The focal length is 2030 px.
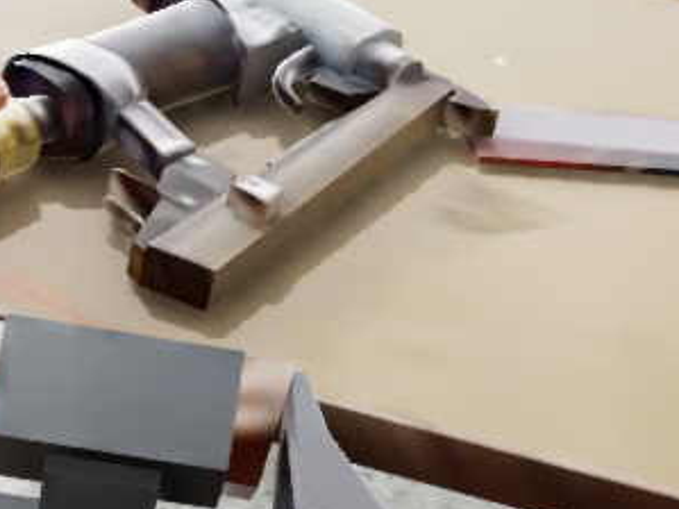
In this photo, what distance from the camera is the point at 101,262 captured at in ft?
2.154

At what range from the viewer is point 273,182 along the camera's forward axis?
69.2 cm

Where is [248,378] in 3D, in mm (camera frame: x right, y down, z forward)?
(-21, 29, 480)

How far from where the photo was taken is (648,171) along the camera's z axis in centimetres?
80.8

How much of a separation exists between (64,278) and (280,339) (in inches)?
2.82

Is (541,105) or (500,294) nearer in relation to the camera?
(500,294)

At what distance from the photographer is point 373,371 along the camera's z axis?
62.8cm

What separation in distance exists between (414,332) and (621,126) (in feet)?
0.723

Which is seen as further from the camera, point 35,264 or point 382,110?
point 382,110

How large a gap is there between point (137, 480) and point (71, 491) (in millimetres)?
12

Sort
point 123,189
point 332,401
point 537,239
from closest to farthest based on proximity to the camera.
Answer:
point 332,401, point 123,189, point 537,239

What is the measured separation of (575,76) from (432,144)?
0.417ft

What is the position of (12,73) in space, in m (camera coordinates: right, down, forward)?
(-0.114, -0.063, 0.708)

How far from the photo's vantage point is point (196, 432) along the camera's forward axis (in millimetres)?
347

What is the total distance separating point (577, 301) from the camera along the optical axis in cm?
70.2

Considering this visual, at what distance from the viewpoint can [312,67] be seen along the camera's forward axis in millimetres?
792

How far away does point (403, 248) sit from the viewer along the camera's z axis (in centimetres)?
71.1
